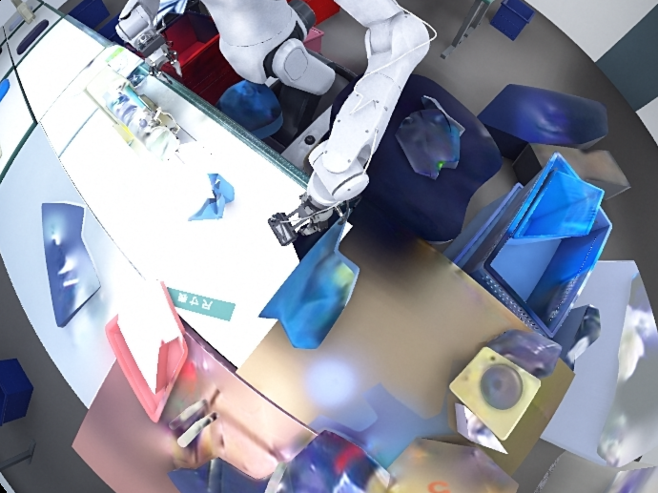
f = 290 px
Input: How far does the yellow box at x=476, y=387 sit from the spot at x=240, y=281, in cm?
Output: Approximately 68.4 cm
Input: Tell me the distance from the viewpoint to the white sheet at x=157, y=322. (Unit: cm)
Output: Approximately 64.1 cm
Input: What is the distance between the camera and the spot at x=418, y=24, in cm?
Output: Approximately 42.3 cm
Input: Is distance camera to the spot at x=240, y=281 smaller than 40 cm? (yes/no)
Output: No
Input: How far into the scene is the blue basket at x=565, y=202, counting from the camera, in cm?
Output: Approximately 94.1 cm
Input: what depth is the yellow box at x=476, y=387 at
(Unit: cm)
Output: Approximately 61.3 cm
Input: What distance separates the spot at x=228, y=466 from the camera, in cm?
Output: Approximately 62.5 cm
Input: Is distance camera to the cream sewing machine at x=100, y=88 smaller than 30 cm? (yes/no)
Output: No
